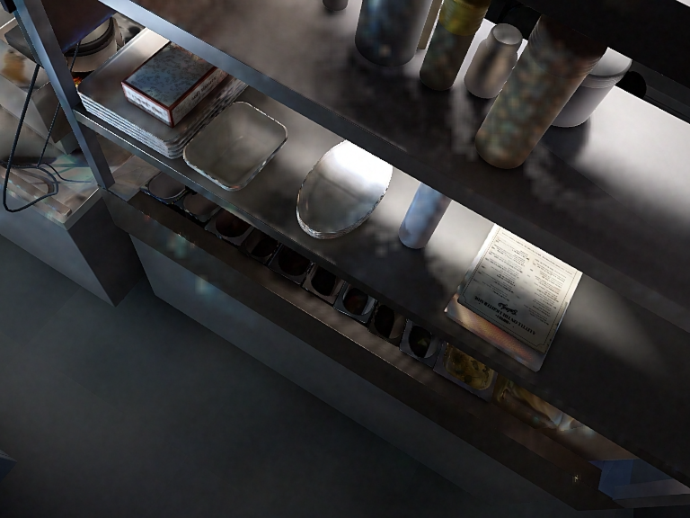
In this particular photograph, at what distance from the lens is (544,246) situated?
708 millimetres

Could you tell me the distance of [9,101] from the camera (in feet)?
4.67

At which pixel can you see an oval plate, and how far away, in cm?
[341, 198], 110.8 cm

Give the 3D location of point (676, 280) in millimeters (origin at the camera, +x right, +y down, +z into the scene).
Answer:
(415, 26, 681)

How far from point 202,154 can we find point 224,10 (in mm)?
379

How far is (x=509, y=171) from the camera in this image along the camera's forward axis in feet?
2.36

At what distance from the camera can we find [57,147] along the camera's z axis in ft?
5.03

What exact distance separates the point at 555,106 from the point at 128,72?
888 millimetres

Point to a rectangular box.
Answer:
[162,92]

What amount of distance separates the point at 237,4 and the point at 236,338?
1.36 m

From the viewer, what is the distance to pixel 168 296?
2.00 m

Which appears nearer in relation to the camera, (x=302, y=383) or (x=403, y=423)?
(x=403, y=423)

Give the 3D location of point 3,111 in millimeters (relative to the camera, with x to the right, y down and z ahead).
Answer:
(-997, -431, 1586)

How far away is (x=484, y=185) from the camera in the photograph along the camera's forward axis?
70.3cm

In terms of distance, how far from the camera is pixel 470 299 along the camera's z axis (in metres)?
1.05

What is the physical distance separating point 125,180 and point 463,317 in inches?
37.76

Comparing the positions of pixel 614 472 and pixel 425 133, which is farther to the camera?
pixel 614 472

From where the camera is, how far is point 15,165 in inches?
59.63

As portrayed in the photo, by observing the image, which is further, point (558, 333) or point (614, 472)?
point (614, 472)
